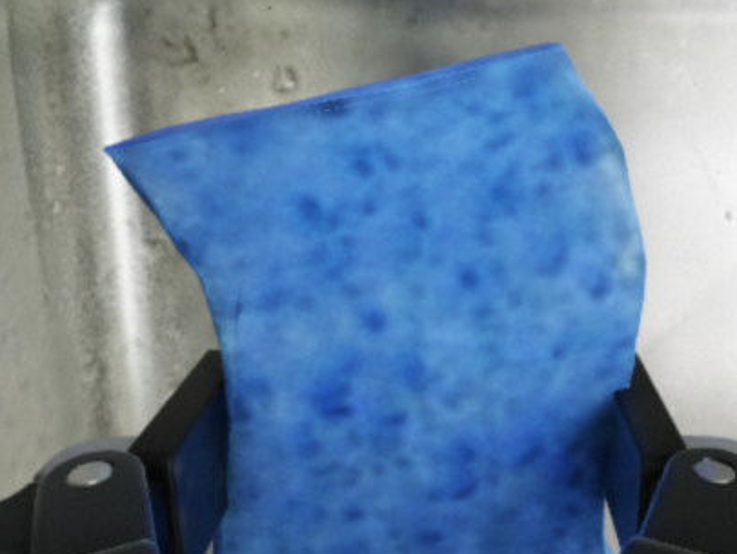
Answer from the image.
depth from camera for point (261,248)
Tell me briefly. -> Close to 11.4 cm.
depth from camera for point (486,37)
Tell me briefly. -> Close to 26.8 cm.
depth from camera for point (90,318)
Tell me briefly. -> Close to 29.7 cm.
